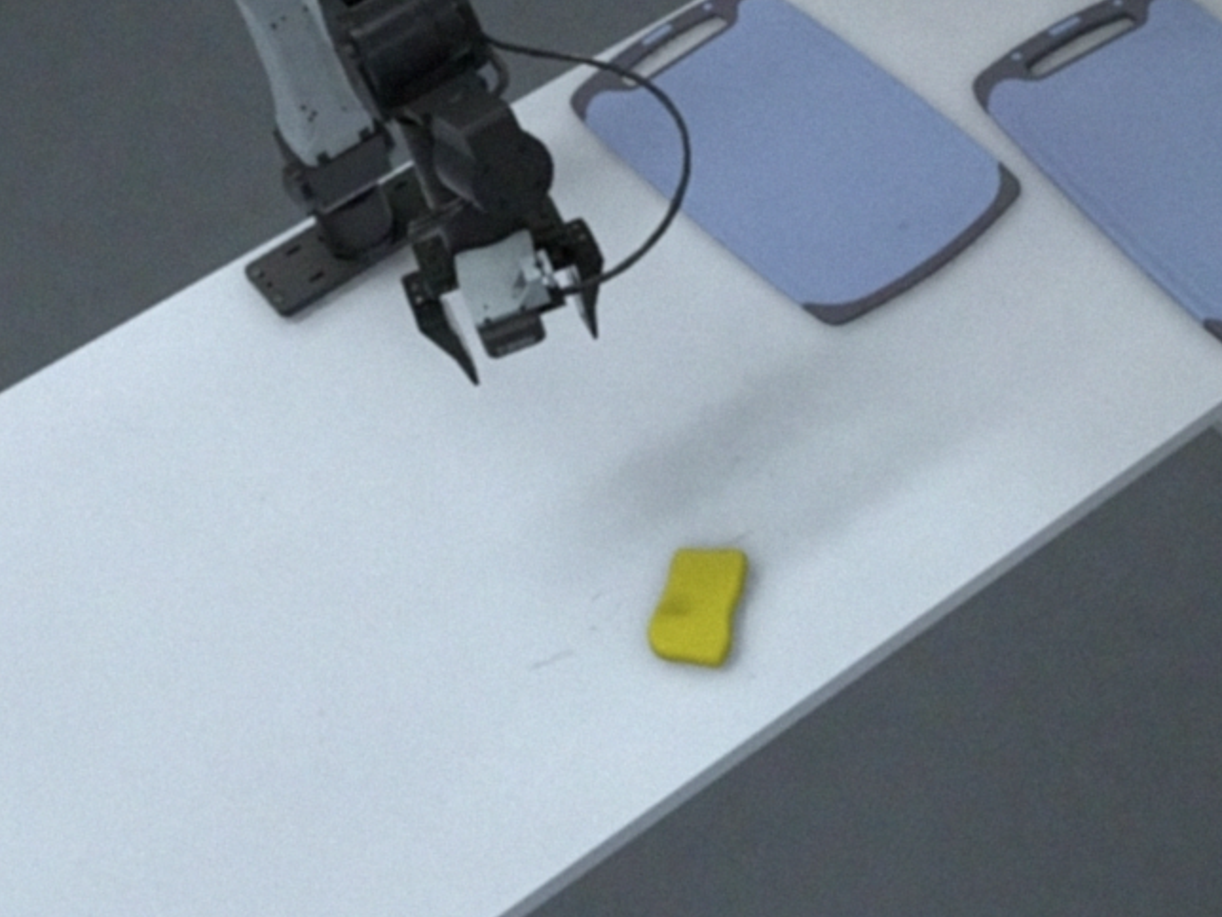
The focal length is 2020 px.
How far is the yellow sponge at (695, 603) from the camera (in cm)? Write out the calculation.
Physical size ≈ 5.7 cm
Endpoints: (662, 596), (733, 611)
Size in pixels = sqrt((733 - 662)^2 + (611 - 596)^2) = 73 px
Distance from the camera = focal length * physical size / size in pixels = 2020 * 5.7 / 73 = 157.7 cm
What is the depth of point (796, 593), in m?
1.55
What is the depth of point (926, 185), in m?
1.77
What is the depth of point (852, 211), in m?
1.75
